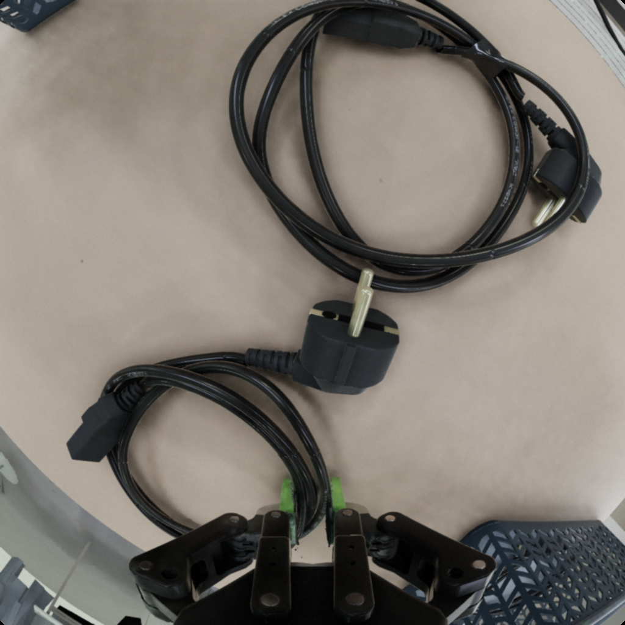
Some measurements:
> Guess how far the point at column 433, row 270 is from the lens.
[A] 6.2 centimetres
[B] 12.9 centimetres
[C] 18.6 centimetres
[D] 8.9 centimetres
B
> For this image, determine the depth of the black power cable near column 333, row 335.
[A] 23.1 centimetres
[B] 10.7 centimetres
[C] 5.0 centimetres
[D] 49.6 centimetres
B
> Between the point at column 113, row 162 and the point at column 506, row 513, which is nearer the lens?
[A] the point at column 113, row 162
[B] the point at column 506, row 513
A
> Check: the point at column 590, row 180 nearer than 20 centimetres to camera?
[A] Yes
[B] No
A
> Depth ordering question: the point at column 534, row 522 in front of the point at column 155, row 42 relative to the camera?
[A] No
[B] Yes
A
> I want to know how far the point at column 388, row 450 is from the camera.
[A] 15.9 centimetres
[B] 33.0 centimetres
A
